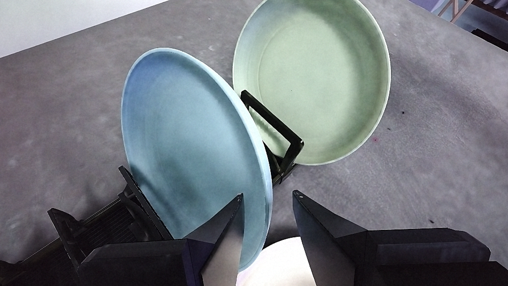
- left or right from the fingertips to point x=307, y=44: right
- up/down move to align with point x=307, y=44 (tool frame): up: 10.8 cm
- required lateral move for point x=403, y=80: right
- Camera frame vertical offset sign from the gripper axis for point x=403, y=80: up
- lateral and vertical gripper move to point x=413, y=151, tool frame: right: 24.0 cm and down: 3.9 cm
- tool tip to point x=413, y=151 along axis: 20.9 cm
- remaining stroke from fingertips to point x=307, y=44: 15.0 cm
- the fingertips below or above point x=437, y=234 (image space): above
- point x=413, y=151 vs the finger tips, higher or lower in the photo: higher
